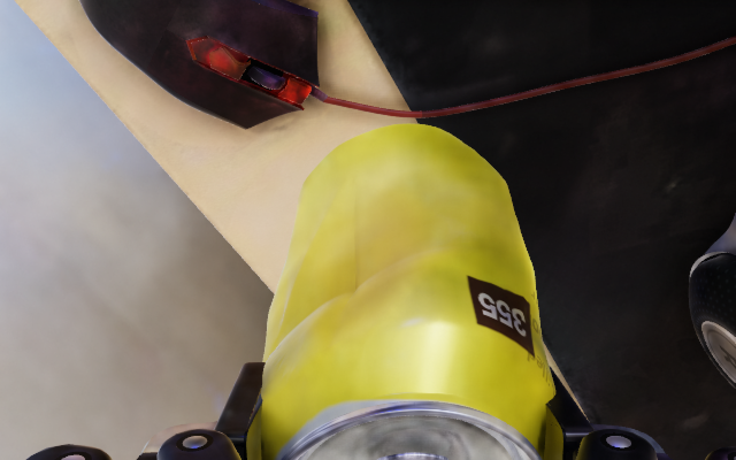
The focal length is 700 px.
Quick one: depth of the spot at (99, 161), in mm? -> 905
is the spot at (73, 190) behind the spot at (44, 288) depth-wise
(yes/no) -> yes
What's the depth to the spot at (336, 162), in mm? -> 207
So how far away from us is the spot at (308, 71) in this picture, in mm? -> 329
